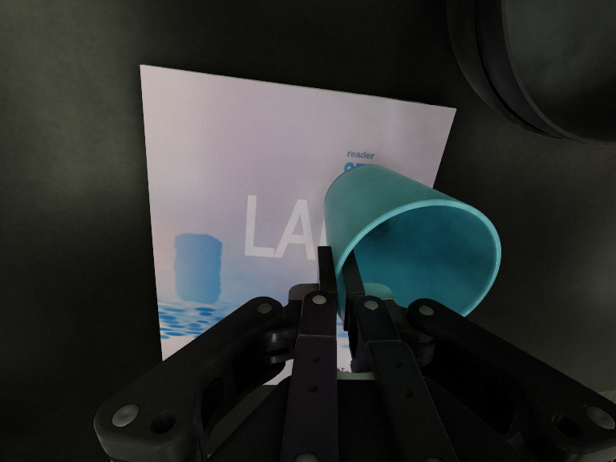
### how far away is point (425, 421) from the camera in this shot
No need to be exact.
8cm

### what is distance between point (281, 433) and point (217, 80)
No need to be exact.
20cm

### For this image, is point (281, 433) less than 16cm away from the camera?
yes

